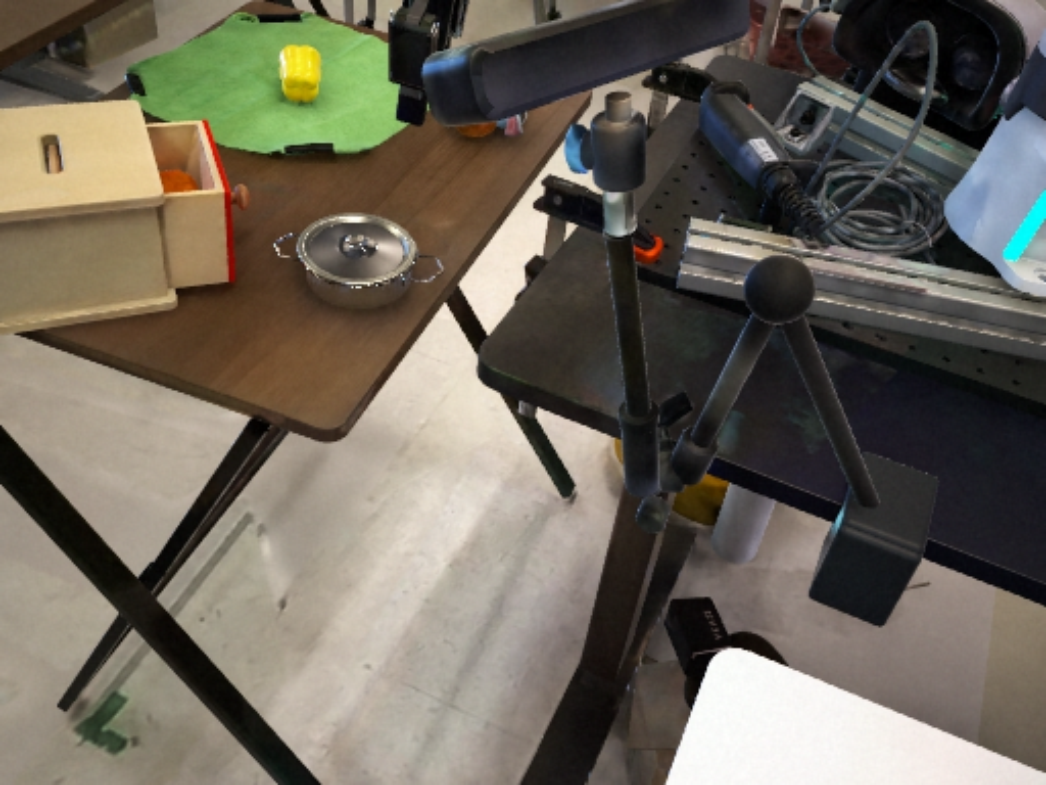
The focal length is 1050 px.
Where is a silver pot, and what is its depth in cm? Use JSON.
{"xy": [376, 293], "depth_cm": 86.5}
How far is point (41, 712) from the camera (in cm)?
132.8
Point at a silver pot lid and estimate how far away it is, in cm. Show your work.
Position in the image: (327, 238)
Opposite edges: (296, 248), (414, 248)
Apparent span = 414 - 296 = 118 px
Real span: about 9.8 cm
Distance = focal length * real span / apparent span = 1050 * 9.8 / 118 = 87.2 cm
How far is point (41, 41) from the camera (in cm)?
91.8
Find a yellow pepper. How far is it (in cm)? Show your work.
Position in the image: (305, 60)
Opposite edges: (300, 47), (300, 100)
Apparent span = 100 - 47 = 53 px
Real span: about 5.6 cm
Distance = focal length * real span / apparent span = 1050 * 5.6 / 53 = 110.9 cm
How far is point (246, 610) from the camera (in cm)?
147.0
